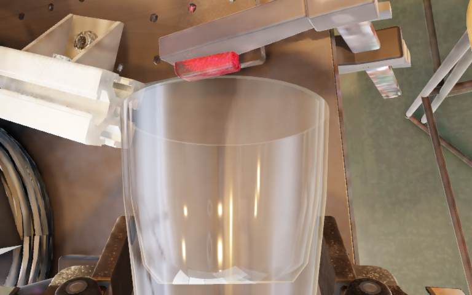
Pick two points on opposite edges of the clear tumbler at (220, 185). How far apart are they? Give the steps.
Real size ≈ 6.5 cm
Endpoints: (122, 185), (326, 185)
Size in the image = 326 − 122 = 204 px
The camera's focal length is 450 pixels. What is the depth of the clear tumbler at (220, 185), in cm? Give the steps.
Depth = focal length × real size ÷ size in the image = 450 × 6.5 ÷ 204 = 14.3 cm
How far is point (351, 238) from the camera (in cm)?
22.7
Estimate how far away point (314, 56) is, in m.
0.240
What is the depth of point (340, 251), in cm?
14.4
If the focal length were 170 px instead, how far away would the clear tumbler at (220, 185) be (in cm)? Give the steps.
Depth = focal length × real size ÷ size in the image = 170 × 6.5 ÷ 204 = 5.4 cm
